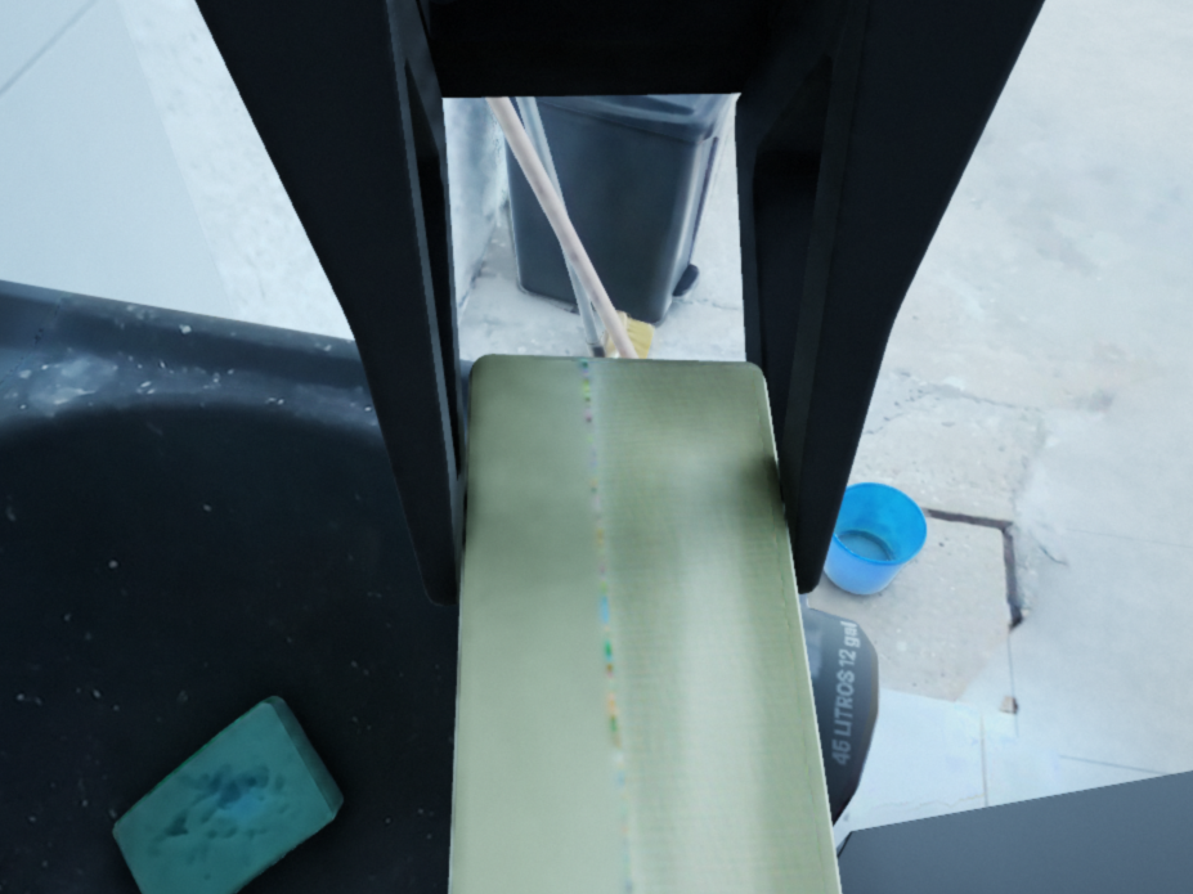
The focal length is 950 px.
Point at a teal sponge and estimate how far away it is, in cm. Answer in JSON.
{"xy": [206, 859], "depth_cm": 51.3}
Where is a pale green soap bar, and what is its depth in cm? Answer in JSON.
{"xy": [632, 674], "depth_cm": 9.7}
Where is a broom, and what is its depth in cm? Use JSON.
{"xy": [568, 234], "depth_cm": 124.3}
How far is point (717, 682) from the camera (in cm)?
9.6
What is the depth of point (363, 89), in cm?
8.8
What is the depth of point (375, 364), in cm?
9.9
